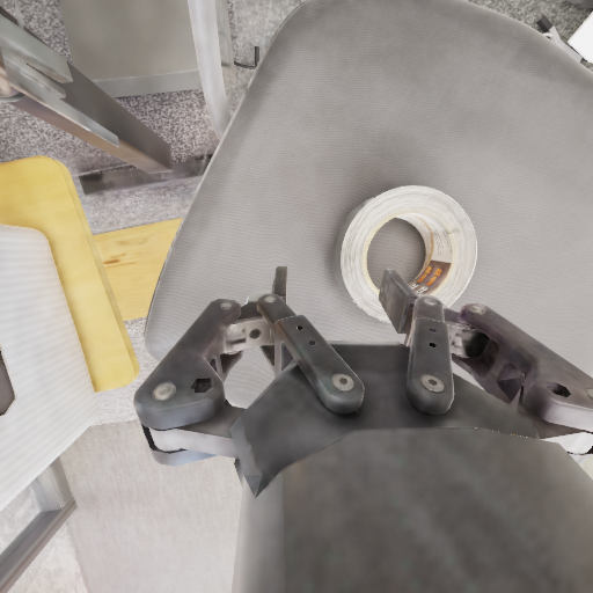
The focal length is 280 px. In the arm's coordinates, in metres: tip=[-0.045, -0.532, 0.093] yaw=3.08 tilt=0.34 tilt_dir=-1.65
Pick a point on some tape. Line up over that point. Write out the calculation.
Tape: at (418, 206)
Going straight down, the gripper lands at: (314, 265)
Error right in the image ≈ 0.081 m
Error up in the image ≈ 0.055 m
Image right, in the arm's axes = (cos(yaw), sin(yaw)) = (cos(3.08), sin(3.08)) = (-0.998, 0.062)
Image up, in the arm's axes = (-sin(yaw), cos(yaw)) = (-0.062, -0.998)
Move = error right × image right + error up × image up = 0.081 × (-0.998, 0.062) + 0.055 × (-0.062, -0.998) = (-0.084, -0.050) m
New position = tip + move = (-0.045, -0.532) + (-0.084, -0.050) = (-0.129, -0.582) m
Length of the move = √((-0.084)² + (-0.050)²) = 0.098 m
Lined up already (within 0.02 m)? 0.098 ≥ 0.02, so no
